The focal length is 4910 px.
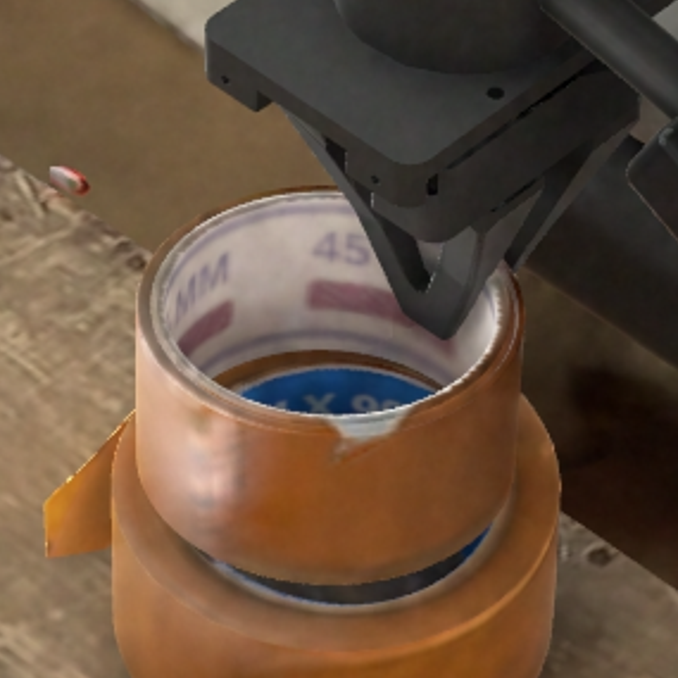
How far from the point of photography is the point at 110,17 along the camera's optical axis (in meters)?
1.73

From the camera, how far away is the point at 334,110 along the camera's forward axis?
105.4 cm

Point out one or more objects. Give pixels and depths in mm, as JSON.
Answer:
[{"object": "orange tape roll", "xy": [381, 517], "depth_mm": 1099}]

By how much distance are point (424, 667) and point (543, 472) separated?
6.1 cm

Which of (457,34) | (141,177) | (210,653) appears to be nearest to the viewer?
(457,34)

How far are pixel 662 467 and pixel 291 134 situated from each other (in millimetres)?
196

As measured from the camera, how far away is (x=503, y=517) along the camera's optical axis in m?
1.14

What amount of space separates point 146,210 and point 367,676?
0.56 m

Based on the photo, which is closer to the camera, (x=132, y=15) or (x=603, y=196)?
(x=603, y=196)

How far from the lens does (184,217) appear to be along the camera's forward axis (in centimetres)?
166.2

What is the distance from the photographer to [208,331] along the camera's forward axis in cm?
115.4

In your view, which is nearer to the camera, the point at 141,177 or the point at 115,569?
the point at 115,569

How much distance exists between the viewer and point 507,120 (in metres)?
1.06

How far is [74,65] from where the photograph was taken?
1715 mm

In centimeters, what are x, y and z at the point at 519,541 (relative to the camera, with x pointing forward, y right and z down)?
(113.6, 4.2, 4.7)

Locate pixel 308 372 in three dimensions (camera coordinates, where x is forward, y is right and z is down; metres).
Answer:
(1.174, -0.007, 0.008)

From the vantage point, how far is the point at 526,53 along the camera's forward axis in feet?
3.49

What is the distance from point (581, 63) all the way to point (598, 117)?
2.1 centimetres
